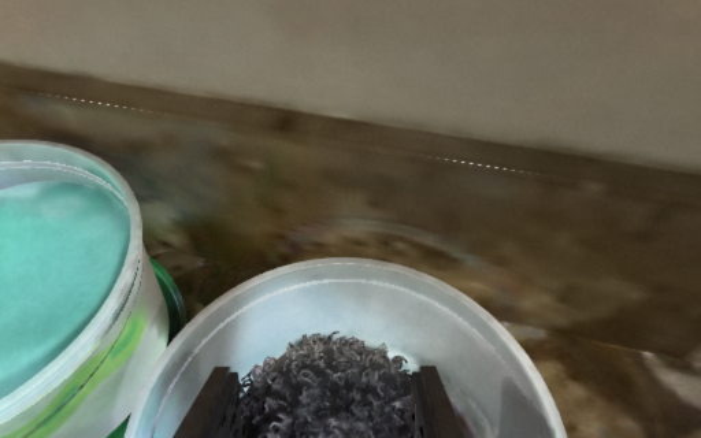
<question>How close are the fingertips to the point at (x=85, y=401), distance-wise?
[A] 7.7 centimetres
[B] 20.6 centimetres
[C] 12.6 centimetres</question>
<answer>[A]</answer>
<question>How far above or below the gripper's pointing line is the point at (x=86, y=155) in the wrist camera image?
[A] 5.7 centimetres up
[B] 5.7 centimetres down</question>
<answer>[A]</answer>
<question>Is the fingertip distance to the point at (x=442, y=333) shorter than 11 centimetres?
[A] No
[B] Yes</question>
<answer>[B]</answer>
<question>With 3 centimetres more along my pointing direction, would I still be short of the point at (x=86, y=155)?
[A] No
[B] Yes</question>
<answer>[B]</answer>
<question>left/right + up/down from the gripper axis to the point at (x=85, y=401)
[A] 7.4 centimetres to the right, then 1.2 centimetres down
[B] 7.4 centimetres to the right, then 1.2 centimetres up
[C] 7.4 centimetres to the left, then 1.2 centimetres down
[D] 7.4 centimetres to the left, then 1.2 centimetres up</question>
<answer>[C]</answer>
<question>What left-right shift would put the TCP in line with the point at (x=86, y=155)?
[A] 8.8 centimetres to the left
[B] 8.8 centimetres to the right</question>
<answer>[A]</answer>
